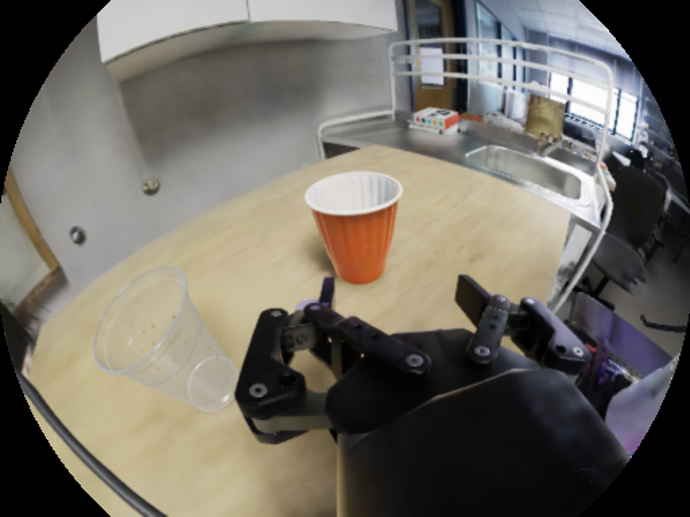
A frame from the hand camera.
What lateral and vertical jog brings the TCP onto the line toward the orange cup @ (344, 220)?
3.8 centimeters to the left; 3.6 centimeters up
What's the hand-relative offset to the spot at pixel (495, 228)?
21.0 centimeters to the right; 1.0 centimeters up; 18.6 centimeters forward
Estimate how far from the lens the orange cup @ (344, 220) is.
21.0 centimeters
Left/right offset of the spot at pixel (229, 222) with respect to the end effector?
27.7 centimeters to the left
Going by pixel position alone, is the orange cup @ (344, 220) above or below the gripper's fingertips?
above
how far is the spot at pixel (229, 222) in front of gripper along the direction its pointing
29.1 centimeters
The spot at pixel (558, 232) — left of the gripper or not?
nope
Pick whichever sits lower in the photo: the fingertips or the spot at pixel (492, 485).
the spot at pixel (492, 485)
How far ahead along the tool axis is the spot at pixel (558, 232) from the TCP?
16.2 centimeters
